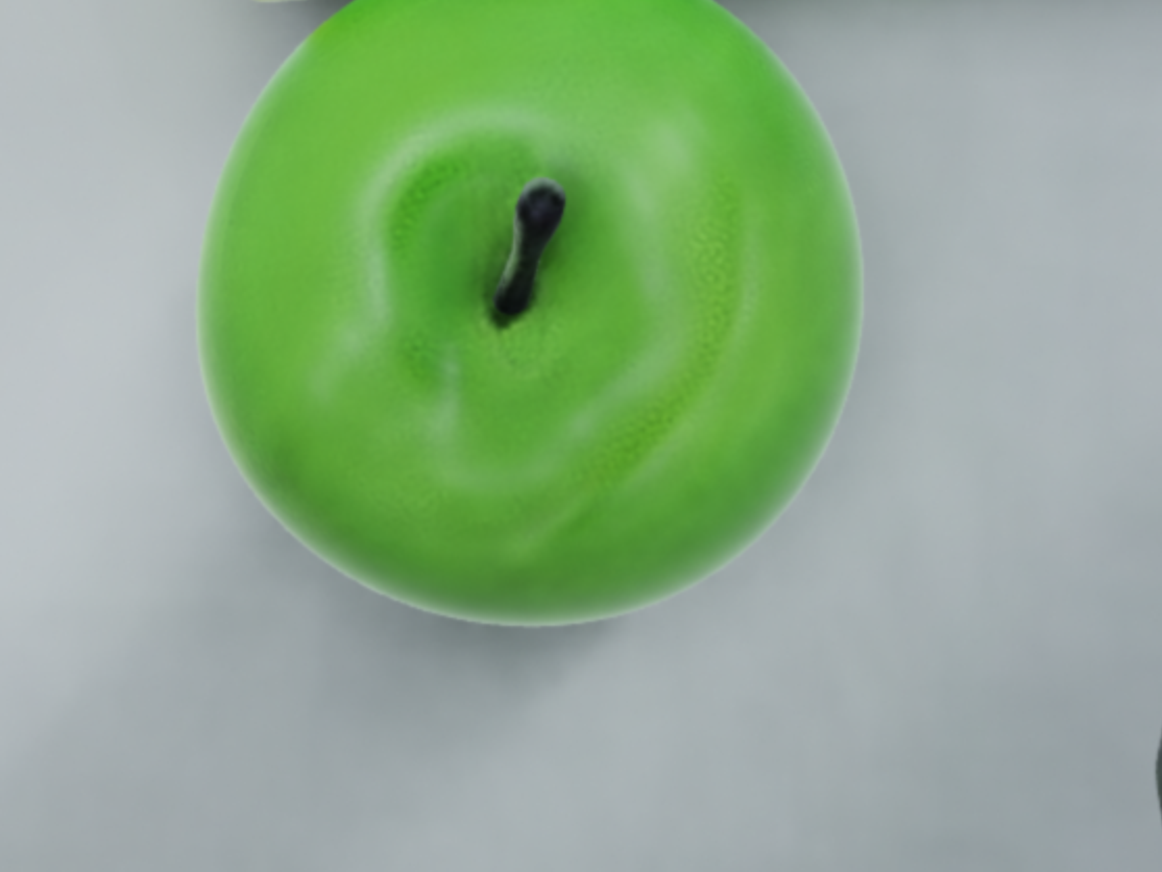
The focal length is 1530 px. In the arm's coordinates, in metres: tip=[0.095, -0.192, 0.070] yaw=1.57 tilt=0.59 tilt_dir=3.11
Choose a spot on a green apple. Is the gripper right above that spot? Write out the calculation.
Green apple: pixel (545, 403)
Where the gripper would land: (564, 614)
Gap right in the picture ≈ -0.001 m
Gap up in the picture ≈ 0.024 m
Picture right, in the arm's axes = (cos(yaw), sin(yaw)) = (cos(1.57), sin(1.57)) = (0.001, 1.000)
Picture up, in the arm's axes = (-sin(yaw), cos(yaw)) = (-1.000, 0.001)
Move = gap right × picture right + gap up × picture up = -0.001 × (0.001, 1.000) + 0.024 × (-1.000, 0.001) = (-0.024, -0.001) m
Goal = tip + move = (0.095, -0.192) + (-0.024, -0.001) = (0.071, -0.193) m
Distance to move = √((-0.024)² + (-0.001)²) = 0.024 m
Lined up (within 0.02 m)? 0.024 ≥ 0.02, so no
